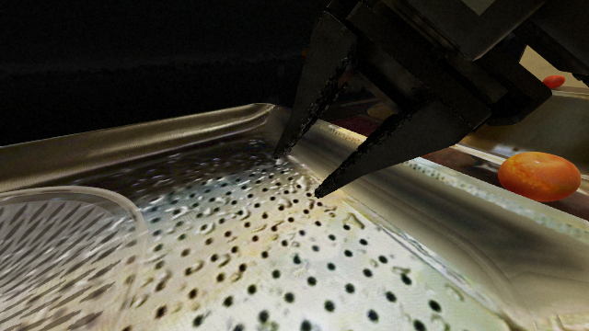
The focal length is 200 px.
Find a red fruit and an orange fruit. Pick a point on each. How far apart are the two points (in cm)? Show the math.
Red fruit: pixel (550, 84), depth ≈ 55.9 cm
Orange fruit: pixel (525, 173), depth ≈ 16.2 cm
Difference across the image ≈ 58.8 cm
Depth difference = 55.9 - 16.2 = 39.7 cm
Distance = sqrt(difference across the image^2 + depth difference^2) = sqrt(58.8^2 + 39.7^2) = 70.9 cm
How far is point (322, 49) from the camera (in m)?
0.089
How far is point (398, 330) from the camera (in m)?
0.096
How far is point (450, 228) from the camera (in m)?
0.143
